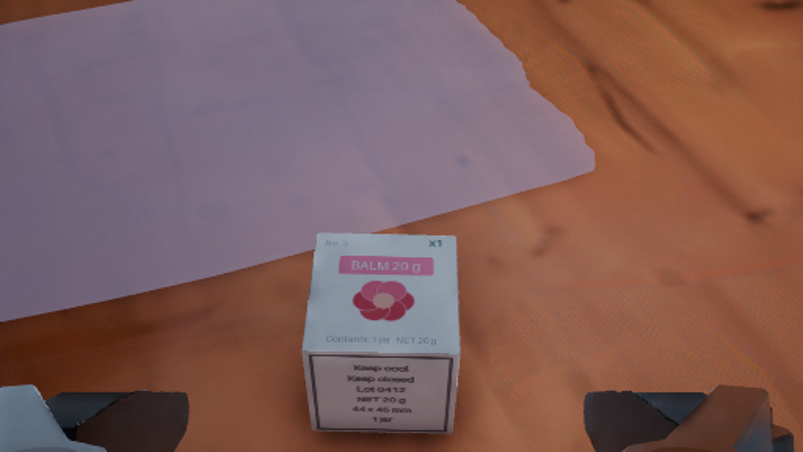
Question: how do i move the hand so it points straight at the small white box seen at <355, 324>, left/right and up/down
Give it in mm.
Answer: 10 millimetres left and 11 millimetres up, then it's aligned.

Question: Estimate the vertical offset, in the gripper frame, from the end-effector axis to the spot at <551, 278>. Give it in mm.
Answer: In the gripper frame, the vertical correction needed to align with the spot at <551, 278> is 20 millimetres up.

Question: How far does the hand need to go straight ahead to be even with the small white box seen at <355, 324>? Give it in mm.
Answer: Roughly 55 millimetres ahead of the tips.

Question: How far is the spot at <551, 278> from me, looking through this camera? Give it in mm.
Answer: 300 millimetres or so.

